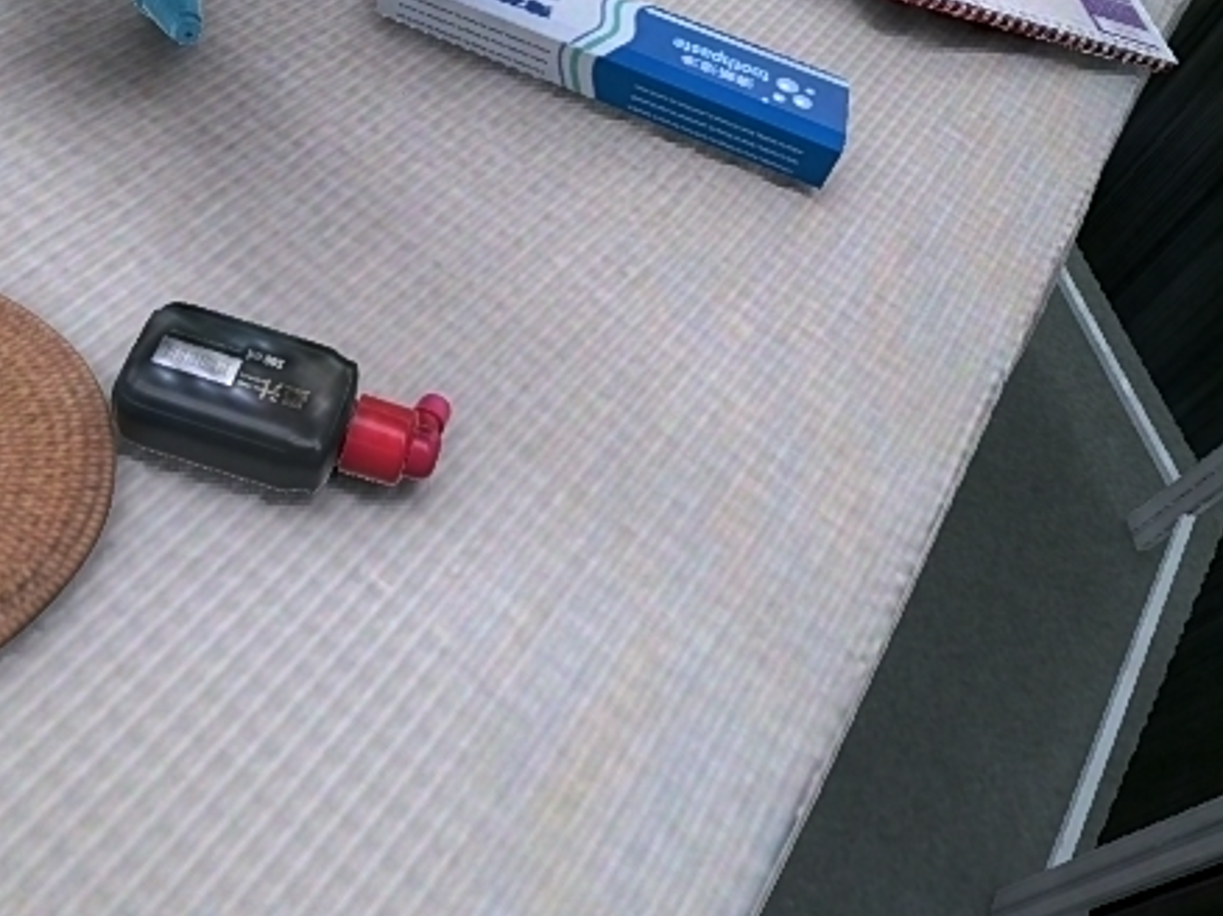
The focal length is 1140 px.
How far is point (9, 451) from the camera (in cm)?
37.1
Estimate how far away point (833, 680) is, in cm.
39.5
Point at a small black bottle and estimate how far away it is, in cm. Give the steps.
Pixel: (230, 414)
Opposite edges: (125, 362), (348, 432)
Span in pixels = √((348 - 125)² + (432 - 362)²) = 234 px
Real span ≈ 7.6 cm
Depth = focal length × real span / span in pixels = 1140 × 7.6 / 234 = 37.0 cm
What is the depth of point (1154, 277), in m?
1.425
